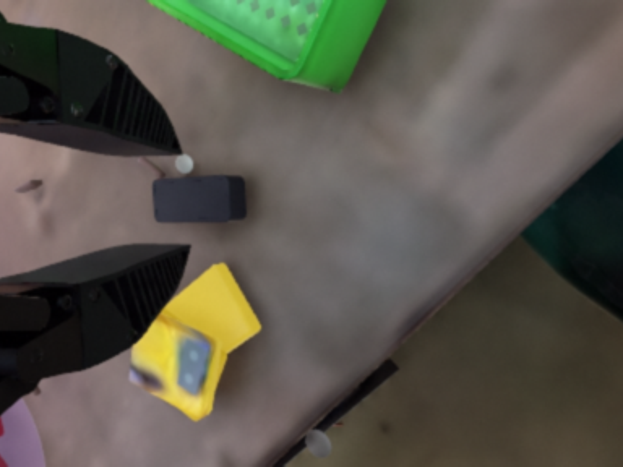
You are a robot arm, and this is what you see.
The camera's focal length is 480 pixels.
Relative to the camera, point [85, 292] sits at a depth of 123 mm.
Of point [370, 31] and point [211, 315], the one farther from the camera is point [211, 315].
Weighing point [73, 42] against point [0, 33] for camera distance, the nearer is point [0, 33].
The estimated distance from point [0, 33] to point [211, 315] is 122 mm.
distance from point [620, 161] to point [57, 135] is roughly 629 mm
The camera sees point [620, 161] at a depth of 570 mm.
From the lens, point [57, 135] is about 138 mm away.
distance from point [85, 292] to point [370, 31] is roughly 117 mm
